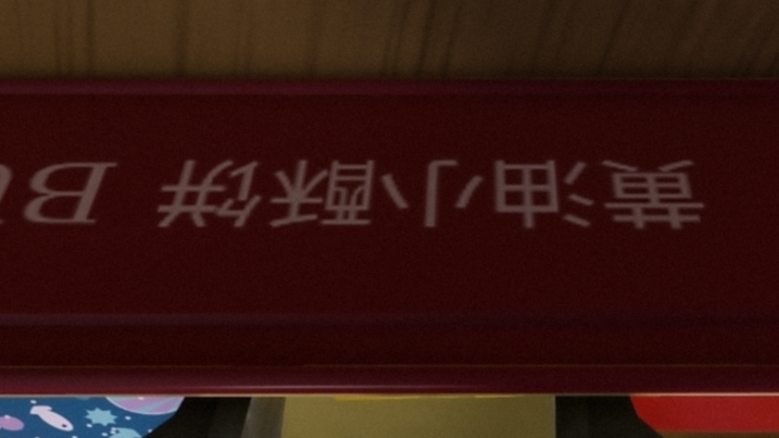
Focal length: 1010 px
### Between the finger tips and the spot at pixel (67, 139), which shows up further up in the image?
the spot at pixel (67, 139)

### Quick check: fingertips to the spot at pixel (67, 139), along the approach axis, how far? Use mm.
11 millimeters

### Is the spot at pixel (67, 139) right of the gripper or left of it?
left

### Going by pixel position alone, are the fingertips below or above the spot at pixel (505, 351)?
above

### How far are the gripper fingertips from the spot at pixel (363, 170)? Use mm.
18 millimeters

